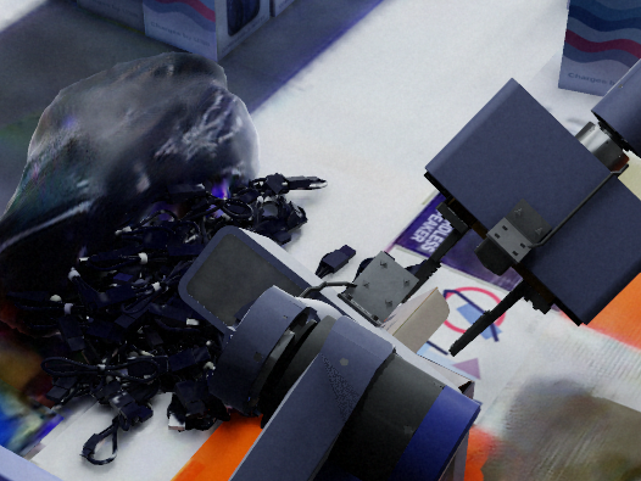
1. How far into the scene is the point at (566,90), counting from the camera?
1.391 m
2. How far into the scene is the point at (499,269), counting from the camera?
0.908 m
3. How far into the scene is the point at (559,473), counting from the camera?
1.029 m
4. How far into the scene is the point at (138,452), counting from the camera?
1.043 m
5. How far into the scene is the point at (63,157), counting from the camera?
1.115 m
6. How far into the scene is the point at (472,193), counting from the camera?
0.936 m
7. Camera-to-point at (159,273) range?
1.116 m
8. How far apart, point to point, are the point at (159,273) and the point at (472,193)?
0.295 m
